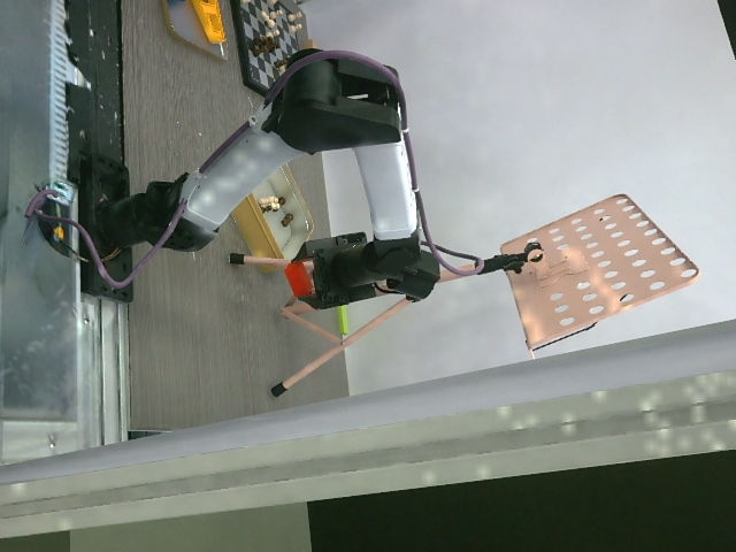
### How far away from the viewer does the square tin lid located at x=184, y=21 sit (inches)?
49.0

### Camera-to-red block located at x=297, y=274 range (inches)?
42.9

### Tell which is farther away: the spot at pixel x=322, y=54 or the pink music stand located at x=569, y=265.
pink music stand located at x=569, y=265

